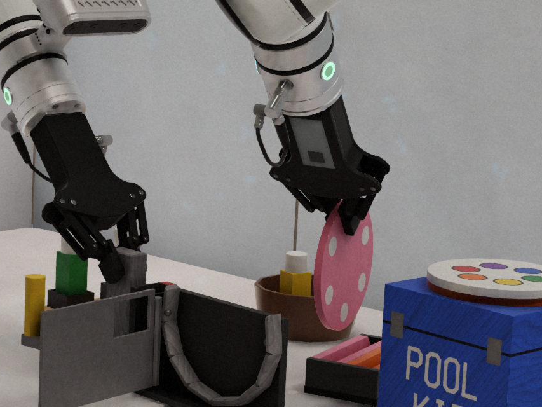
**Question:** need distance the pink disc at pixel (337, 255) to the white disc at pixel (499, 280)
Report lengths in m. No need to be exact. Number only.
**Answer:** 0.2

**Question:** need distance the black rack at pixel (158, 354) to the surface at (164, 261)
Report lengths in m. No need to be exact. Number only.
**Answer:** 0.5

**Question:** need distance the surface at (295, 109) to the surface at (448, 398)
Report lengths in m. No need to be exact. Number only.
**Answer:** 0.2

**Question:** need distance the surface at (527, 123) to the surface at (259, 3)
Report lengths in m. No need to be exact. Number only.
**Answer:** 0.7

